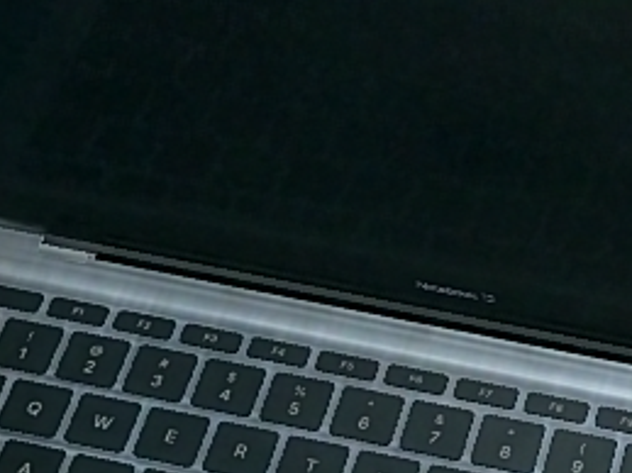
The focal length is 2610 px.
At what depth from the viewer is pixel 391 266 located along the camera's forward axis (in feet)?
2.287

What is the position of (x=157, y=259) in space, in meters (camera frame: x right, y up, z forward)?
(-0.044, -0.006, 0.726)

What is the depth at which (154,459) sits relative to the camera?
2.231ft

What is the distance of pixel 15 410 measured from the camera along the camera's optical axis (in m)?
0.693

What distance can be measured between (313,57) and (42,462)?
0.423 feet

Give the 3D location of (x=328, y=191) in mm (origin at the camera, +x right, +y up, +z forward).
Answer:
(3, 12, 682)

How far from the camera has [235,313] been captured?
2.323 feet

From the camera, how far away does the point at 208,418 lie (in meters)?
0.687

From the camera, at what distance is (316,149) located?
2.201 feet

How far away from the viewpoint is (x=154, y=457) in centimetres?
68.0

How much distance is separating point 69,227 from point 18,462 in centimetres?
7.5

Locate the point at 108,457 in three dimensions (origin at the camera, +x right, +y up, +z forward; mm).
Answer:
(-53, -57, 682)

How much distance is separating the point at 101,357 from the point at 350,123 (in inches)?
3.89

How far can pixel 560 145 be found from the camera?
0.642 metres

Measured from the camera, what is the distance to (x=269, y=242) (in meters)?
0.705
